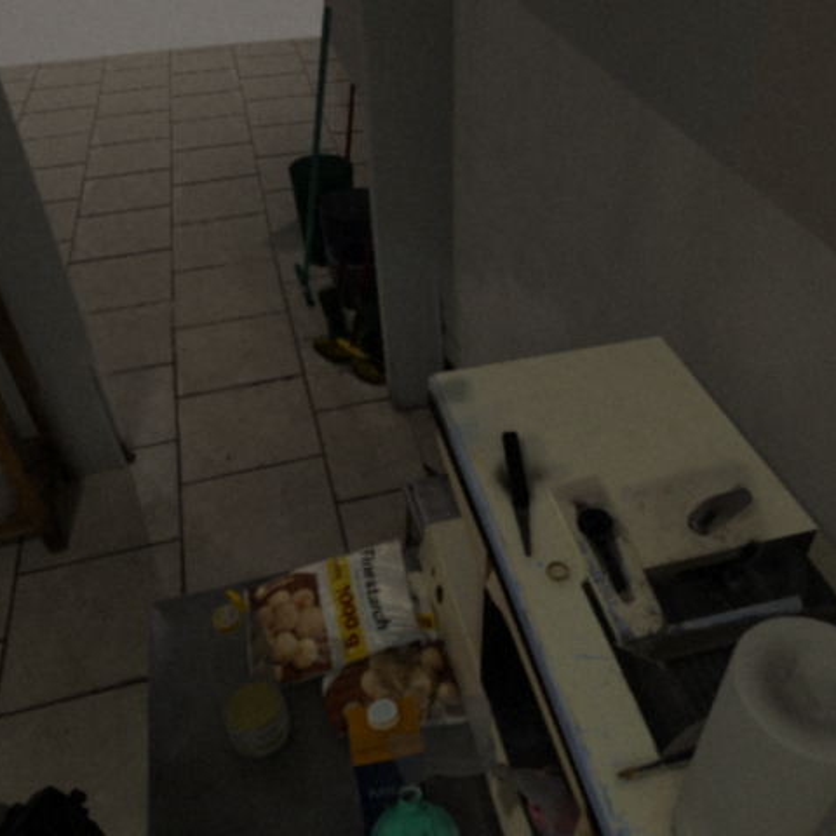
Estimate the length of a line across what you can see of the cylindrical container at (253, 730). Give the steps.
Actual size ≈ 7.4 cm
Edges: (210, 682), (275, 666)
Apparent size = √((275 - 210)² + (682 - 666)²) = 67 px
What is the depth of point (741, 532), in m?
0.844
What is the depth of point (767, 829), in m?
0.512
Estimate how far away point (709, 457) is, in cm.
93.1
